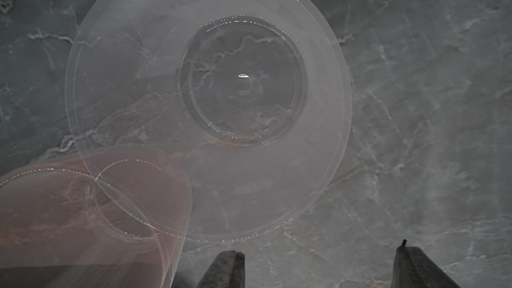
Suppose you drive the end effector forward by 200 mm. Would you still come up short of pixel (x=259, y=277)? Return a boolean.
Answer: False
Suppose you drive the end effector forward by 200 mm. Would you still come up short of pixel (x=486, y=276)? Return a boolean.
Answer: False
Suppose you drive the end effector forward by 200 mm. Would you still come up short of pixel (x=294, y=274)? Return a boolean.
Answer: False
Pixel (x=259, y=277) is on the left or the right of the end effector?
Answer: Left
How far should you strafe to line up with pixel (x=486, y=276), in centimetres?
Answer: 10.0 cm right
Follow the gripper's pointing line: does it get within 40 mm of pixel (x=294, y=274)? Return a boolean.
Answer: False
